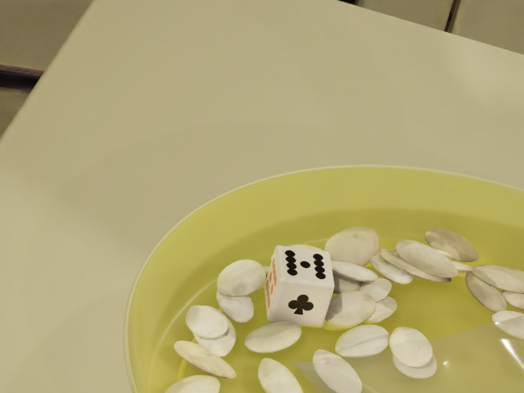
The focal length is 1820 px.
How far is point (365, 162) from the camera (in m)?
0.580
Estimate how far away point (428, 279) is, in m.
0.527
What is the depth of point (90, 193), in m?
0.535
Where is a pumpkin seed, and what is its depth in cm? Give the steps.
Location: (449, 239)
Opposite edges: (427, 230), (477, 259)
Size in the image = sqrt((477 - 427)**2 + (259 - 230)**2) = 58 px
True size ~ 1.7 cm
Depth = focal length * true size / size in the image = 1820 * 1.7 / 58 = 53.3 cm
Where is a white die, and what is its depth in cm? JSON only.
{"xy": [296, 301], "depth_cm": 49.5}
